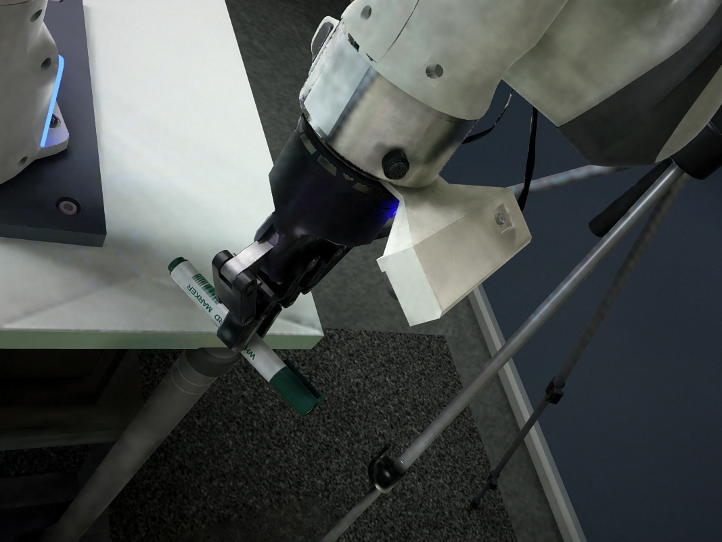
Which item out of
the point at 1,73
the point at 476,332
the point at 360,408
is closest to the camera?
the point at 1,73

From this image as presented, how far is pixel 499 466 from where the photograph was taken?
4.259 ft

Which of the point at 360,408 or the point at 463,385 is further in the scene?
the point at 463,385

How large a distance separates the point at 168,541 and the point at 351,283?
78.5cm

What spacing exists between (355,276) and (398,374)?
11.47 inches

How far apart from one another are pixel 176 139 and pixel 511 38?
0.41m

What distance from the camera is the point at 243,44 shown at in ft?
6.81

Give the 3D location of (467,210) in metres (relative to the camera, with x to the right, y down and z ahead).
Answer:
(0.058, -0.033, 0.354)

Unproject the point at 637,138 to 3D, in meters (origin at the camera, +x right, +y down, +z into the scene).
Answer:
(0.144, -0.069, 0.335)

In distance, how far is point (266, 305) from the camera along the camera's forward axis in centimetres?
41.0

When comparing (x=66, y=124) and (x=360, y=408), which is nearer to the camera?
(x=66, y=124)

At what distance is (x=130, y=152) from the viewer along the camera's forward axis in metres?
0.58

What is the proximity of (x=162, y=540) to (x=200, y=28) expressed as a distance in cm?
81.4

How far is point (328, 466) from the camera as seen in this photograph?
1344mm

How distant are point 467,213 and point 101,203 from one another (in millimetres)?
303

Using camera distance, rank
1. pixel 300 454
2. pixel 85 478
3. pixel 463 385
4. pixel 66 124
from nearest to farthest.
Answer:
pixel 66 124
pixel 85 478
pixel 300 454
pixel 463 385

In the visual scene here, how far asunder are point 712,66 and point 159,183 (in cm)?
43.6

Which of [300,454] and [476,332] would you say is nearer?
[300,454]

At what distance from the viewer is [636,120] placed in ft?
1.07

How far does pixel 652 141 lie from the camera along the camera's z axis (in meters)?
0.34

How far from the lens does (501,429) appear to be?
1.67 metres

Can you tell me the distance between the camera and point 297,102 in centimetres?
204.6

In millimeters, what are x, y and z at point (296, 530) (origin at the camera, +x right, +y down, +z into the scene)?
(-120, 484, 1227)
